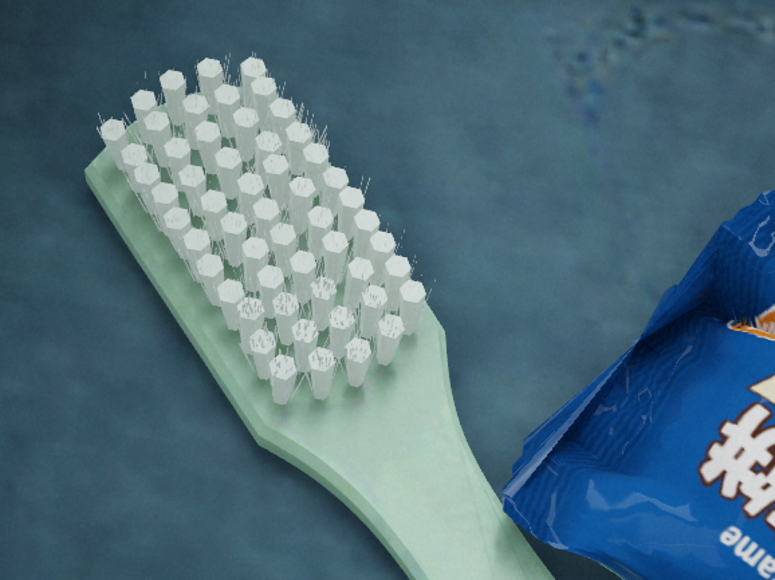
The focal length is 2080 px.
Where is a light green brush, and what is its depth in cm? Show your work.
Location: (207, 202)
Endpoints: (256, 441), (438, 322)
Apparent span = √((438 - 256)² + (441 - 322)²) = 217 px
True span ≈ 3.3 cm
Depth = focal length × true span / apparent span = 2080 × 3.3 / 217 = 31.6 cm
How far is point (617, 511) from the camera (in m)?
0.285
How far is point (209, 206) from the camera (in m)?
0.308
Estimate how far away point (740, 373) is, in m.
0.294
